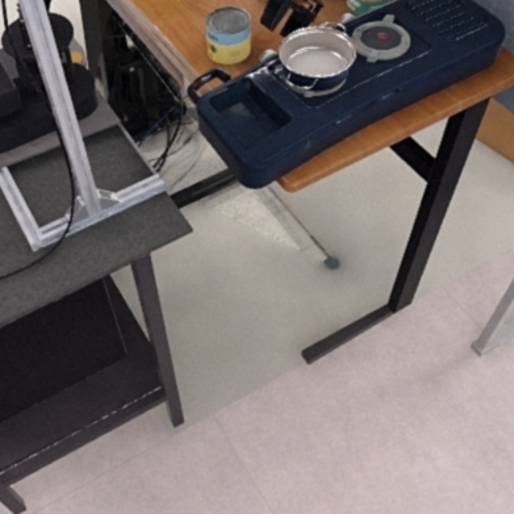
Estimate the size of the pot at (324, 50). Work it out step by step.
Physical size ≈ 9.8 cm
Edges: (282, 67), (356, 48)
Size in the image = √((356 - 282)² + (67 - 48)²) = 76 px
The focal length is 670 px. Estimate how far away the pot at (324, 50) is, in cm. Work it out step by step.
Distance from the camera = focal length · physical size / size in the image = 670 · 9.8 / 76 = 86.4 cm
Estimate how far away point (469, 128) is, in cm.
101.9
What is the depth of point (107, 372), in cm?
127.6
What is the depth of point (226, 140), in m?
0.851
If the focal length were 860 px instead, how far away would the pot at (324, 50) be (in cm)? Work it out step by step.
Distance from the camera = focal length · physical size / size in the image = 860 · 9.8 / 76 = 110.9 cm
